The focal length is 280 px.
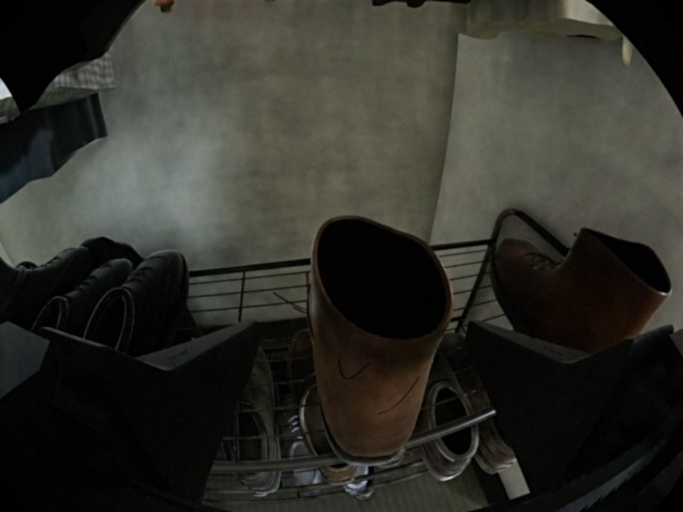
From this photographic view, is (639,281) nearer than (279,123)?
Yes

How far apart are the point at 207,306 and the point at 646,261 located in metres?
0.939

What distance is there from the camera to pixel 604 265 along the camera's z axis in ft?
0.458

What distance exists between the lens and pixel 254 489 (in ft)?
0.911

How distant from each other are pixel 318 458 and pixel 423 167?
63.8cm

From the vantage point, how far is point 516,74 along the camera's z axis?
1.126 feet

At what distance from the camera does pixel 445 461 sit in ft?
0.902

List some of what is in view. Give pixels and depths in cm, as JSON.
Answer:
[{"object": "shoe rack", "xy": [564, 249], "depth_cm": 30.9}, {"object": "brown boot", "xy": [377, 323], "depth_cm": 28.8}]

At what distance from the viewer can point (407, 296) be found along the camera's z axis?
17.1cm

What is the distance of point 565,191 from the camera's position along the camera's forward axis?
312 mm

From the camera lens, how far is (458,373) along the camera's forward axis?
40.3 centimetres

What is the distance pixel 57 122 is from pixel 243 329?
1.509ft

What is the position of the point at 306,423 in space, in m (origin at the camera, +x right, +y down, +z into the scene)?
(-0.054, 0.259, 0.374)

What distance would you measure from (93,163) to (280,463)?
715mm

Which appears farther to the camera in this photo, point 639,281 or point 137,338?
point 137,338

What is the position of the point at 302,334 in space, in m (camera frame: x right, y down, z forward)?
(-0.072, 0.144, 0.495)

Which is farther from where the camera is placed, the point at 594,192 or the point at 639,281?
the point at 594,192

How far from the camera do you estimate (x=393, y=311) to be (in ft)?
0.989
